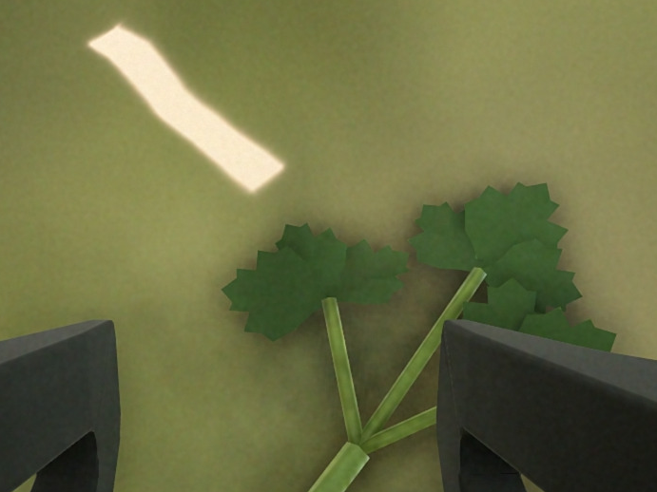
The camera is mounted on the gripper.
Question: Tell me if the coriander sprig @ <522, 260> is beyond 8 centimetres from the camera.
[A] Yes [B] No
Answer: A

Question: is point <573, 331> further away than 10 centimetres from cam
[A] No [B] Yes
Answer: B

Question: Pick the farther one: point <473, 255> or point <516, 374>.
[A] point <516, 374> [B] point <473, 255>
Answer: B

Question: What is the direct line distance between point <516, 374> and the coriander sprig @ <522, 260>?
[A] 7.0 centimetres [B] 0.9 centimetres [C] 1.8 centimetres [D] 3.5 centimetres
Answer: A

